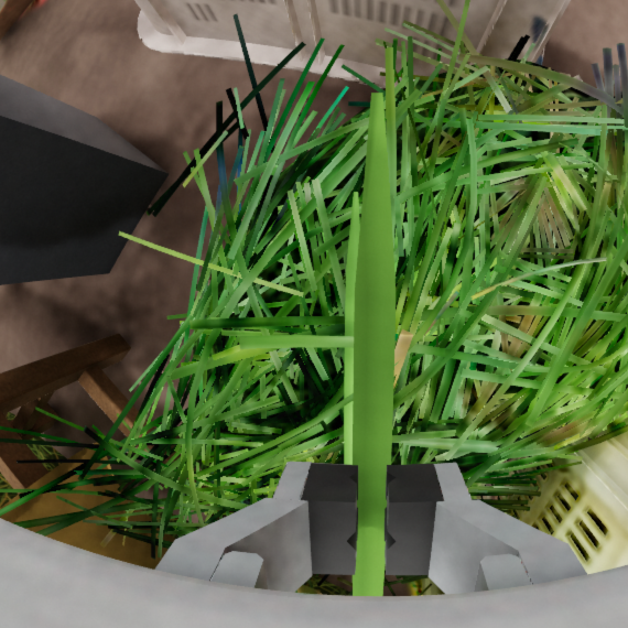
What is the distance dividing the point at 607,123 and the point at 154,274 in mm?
456

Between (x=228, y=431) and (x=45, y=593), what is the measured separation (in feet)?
0.662

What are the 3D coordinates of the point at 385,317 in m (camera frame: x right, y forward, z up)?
(0.013, 0.077, -0.001)

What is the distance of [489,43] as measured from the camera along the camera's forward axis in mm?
290

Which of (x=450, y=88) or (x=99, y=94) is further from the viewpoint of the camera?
(x=99, y=94)

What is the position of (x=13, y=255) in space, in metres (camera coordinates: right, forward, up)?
(-0.254, 0.299, 0.044)

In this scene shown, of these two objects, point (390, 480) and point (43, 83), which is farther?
point (43, 83)

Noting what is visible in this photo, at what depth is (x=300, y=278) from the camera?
208 mm

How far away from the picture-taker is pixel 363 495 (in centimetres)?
8.3

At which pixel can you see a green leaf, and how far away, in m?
(368, 353), 0.079 m

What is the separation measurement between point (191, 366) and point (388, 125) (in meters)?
0.159

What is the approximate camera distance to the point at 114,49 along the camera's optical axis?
0.441 metres

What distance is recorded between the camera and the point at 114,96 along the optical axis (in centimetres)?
45.0

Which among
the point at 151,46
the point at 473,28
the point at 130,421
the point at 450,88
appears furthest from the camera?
the point at 151,46

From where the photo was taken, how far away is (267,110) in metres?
0.428

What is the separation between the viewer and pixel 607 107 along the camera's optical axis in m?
0.178

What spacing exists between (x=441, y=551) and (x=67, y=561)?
0.191ft

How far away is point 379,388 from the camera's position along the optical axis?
0.080 metres
